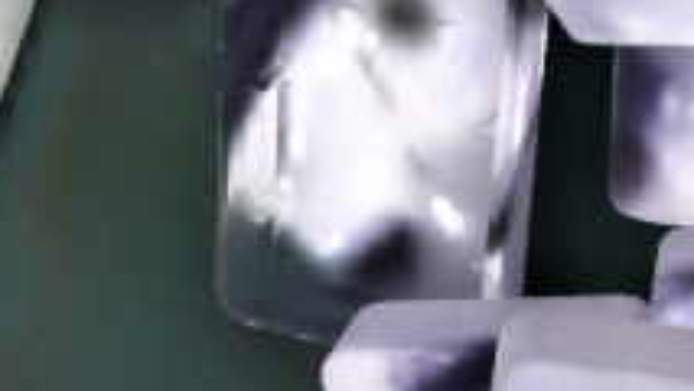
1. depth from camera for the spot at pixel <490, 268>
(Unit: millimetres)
179 mm.
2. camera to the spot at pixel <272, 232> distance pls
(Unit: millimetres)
204 mm.
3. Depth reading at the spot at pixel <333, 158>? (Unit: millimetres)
197 mm.
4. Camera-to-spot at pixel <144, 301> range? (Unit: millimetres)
217 mm.
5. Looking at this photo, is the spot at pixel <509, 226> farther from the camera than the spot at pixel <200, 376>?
No.
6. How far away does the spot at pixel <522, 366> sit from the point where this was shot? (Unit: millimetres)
148 mm.
